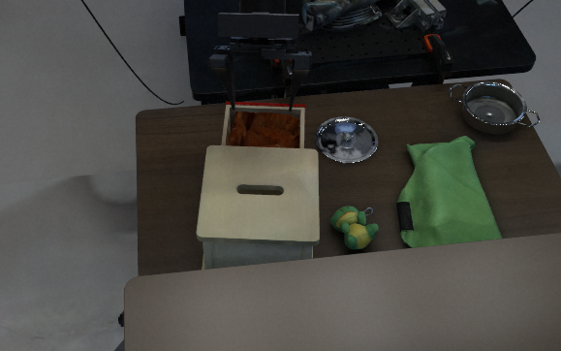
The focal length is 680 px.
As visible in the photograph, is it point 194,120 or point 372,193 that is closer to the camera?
point 372,193

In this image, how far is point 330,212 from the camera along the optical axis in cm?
97.3

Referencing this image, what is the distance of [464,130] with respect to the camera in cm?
108.7

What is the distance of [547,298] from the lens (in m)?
0.749

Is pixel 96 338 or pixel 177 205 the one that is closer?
pixel 177 205

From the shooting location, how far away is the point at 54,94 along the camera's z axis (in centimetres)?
215.0

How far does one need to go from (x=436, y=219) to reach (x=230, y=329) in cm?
36.5

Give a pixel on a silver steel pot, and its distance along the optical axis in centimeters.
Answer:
(488,98), 113.4 centimeters

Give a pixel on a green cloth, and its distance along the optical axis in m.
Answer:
(435, 216), 0.944 m

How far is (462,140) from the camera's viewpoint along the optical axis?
3.408 feet

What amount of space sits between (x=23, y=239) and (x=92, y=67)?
69.9 cm

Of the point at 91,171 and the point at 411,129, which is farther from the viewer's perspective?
the point at 91,171

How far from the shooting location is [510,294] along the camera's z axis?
29.54 inches

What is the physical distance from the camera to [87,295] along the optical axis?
1.680 metres

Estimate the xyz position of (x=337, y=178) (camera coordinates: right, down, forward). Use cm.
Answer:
(8.5, 0.5, 101.5)

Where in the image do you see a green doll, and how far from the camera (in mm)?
(358, 239), 917 mm

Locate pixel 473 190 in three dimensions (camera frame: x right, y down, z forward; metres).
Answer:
(0.278, 0.022, 0.993)

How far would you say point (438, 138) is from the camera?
107.4 centimetres

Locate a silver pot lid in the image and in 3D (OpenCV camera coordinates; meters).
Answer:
[346, 144], at (0.102, -0.047, 1.055)

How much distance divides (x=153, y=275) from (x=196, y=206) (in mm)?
236

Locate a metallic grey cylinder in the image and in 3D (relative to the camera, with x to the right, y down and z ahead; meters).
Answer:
(331,3), at (0.089, -0.299, 1.189)

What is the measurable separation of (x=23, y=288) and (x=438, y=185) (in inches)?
45.56
